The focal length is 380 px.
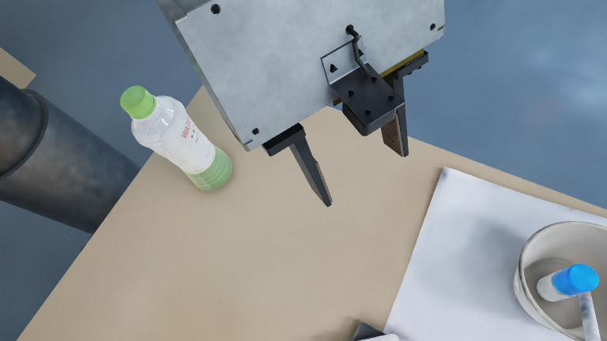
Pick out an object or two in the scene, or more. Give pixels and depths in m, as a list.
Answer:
- whitish-grey pen (586, 309): 0.342 m
- glue stick (546, 287): 0.390 m
- water bottle (197, 150): 0.476 m

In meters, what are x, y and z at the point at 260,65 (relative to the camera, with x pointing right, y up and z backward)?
(-0.022, 0.054, -0.197)

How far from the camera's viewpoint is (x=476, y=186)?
47.4 centimetres

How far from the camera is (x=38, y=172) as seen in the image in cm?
51.8

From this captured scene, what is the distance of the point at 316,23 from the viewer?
19.9 centimetres

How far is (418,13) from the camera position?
22.7cm

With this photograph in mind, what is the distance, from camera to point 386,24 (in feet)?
0.723

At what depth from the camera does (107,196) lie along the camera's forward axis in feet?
2.077

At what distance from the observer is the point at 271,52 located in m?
0.196

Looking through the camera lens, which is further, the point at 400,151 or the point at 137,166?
the point at 137,166

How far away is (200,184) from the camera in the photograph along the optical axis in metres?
0.539

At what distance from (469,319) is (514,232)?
0.114 metres

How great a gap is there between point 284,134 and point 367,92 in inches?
2.25

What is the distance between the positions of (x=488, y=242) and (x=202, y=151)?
365 mm

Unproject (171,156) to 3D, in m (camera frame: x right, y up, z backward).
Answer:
(-0.158, 0.017, -0.457)

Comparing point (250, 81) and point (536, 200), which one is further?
point (536, 200)

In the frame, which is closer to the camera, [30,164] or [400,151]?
[400,151]
